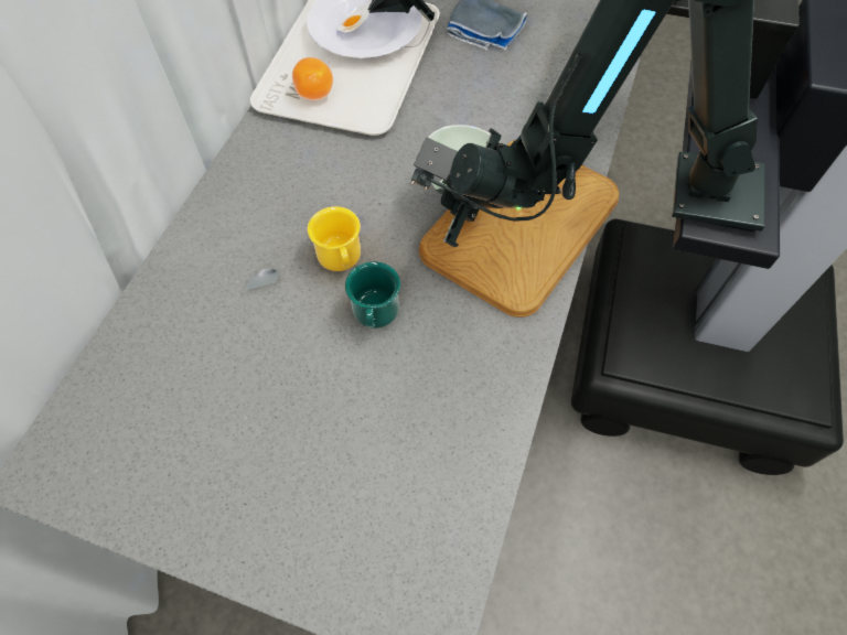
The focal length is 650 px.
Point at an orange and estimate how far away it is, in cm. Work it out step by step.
Position in the image: (304, 77)
Edge pixels: (312, 57), (312, 100)
Size in pixels = 100 - 57 = 43 px
Real size ≈ 7.4 cm
Distance = focal length · real size / size in pixels = 650 · 7.4 / 43 = 111.9 cm
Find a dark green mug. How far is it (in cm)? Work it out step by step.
Position in the image: (362, 287)
Edge pixels: (372, 261), (372, 328)
Size in pixels = 328 - 261 = 67 px
Real size ≈ 9.9 cm
Distance = focal length · real size / size in pixels = 650 · 9.9 / 67 = 96.0 cm
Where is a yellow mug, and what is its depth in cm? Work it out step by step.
Position in the image: (336, 255)
Edge pixels: (334, 207), (334, 270)
Size in pixels = 270 - 207 = 63 px
Real size ≈ 9.8 cm
Distance = focal length · real size / size in pixels = 650 · 9.8 / 63 = 101.1 cm
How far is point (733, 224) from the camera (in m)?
0.895
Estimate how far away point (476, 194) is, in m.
0.783
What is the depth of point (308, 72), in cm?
115.2
